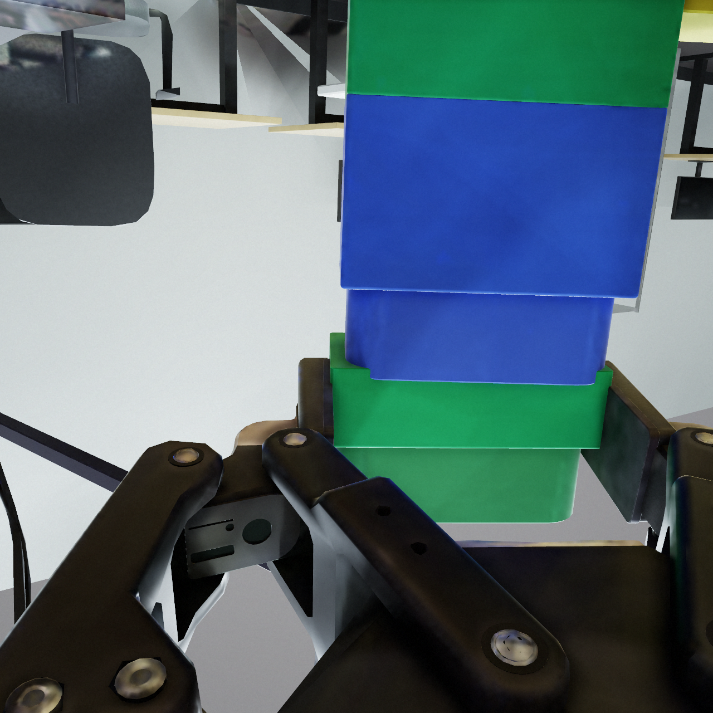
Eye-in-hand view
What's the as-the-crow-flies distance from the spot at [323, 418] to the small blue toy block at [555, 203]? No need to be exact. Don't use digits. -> six centimetres
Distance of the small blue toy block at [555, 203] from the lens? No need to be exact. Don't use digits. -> fourteen centimetres
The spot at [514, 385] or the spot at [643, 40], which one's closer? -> the spot at [643, 40]
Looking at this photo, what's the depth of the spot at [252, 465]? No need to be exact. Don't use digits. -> twelve centimetres
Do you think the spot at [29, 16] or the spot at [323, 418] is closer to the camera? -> the spot at [323, 418]
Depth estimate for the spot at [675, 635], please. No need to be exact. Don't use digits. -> eight centimetres
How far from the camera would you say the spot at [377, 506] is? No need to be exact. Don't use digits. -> nine centimetres
